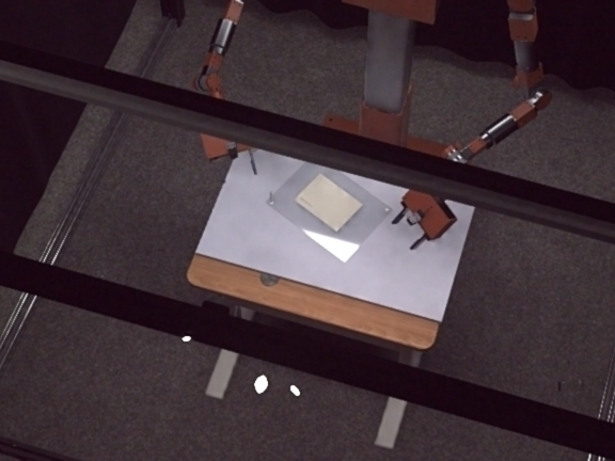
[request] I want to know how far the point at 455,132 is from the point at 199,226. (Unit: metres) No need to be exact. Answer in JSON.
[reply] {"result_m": 1.1}
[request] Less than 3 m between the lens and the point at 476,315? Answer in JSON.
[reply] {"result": false}
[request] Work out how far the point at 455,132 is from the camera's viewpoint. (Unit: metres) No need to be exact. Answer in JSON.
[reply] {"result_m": 5.5}
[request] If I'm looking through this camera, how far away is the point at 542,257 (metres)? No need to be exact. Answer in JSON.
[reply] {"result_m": 5.2}
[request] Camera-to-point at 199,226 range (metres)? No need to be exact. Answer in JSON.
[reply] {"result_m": 5.3}
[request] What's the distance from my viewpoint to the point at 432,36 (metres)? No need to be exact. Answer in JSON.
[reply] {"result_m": 5.4}
